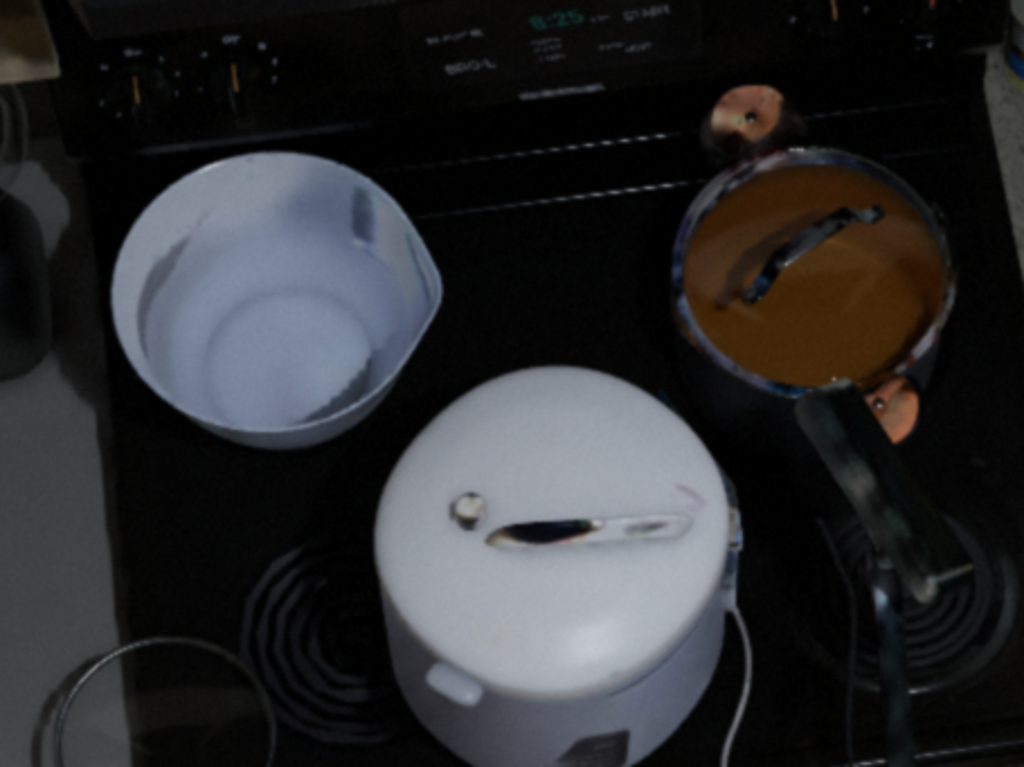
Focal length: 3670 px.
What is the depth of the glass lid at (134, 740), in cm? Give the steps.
Actual size ≈ 17.6 cm
Opposite edges: (51, 740), (276, 740)
Size in the image = 276 - 51 = 225 px
Depth = focal length * actual size / size in the image = 3670 * 17.6 / 225 = 287.1 cm
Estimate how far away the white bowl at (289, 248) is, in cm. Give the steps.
Actual size ≈ 24.1 cm
Opposite edges: (144, 209), (397, 377)
Size in the image = sqrt((397 - 144)^2 + (377 - 209)^2) = 304 px
Depth = focal length * actual size / size in the image = 3670 * 24.1 / 304 = 290.9 cm
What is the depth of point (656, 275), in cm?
306.8
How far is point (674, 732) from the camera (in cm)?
291.9
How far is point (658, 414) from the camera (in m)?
2.747
